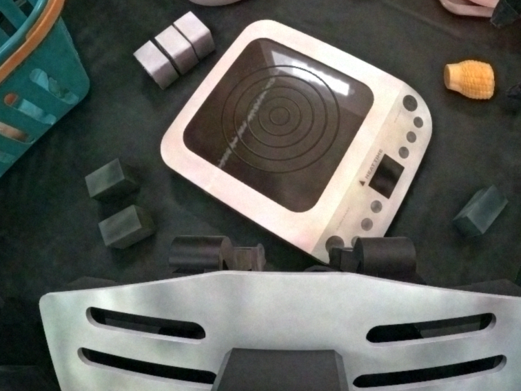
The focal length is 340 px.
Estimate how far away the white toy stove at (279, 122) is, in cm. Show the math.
Physical size: about 18.1 cm
Edge pixels: (205, 78), (403, 197)
Size in pixels = sqrt((403 - 205)^2 + (197 - 78)^2) = 231 px
Distance = focal length * physical size / size in pixels = 340 * 18.1 / 231 = 26.6 cm
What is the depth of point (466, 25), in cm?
32.2
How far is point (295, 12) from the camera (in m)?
0.327
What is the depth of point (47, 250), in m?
0.257
